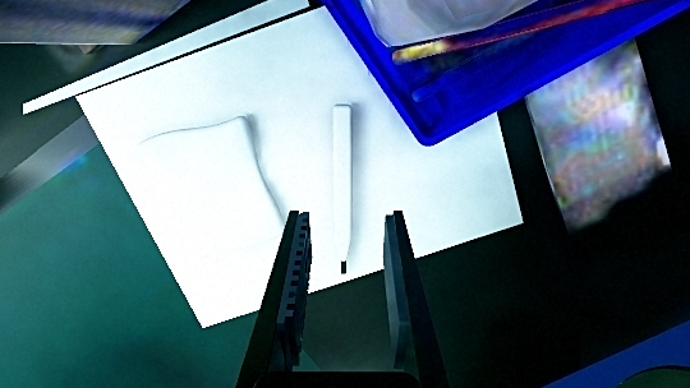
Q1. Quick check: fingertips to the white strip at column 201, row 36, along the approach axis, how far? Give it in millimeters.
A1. Roughly 76 millimeters.

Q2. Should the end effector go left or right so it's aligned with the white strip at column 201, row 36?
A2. Left, I think.

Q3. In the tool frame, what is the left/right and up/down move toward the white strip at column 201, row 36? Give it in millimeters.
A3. It's 71 millimeters left and 59 millimeters up in the gripper's frame.

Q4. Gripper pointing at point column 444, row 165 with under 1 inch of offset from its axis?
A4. No.

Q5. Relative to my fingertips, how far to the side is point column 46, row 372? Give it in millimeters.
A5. Probably 202 millimeters left.

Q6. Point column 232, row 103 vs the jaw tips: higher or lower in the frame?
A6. Point column 232, row 103 is higher in the frame.

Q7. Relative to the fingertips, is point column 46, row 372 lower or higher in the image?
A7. In the image, point column 46, row 372 appears lower than the fingertips.

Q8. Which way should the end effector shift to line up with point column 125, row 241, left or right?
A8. That's left.

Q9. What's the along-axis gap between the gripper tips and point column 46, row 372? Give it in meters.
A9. 0.027 meters.

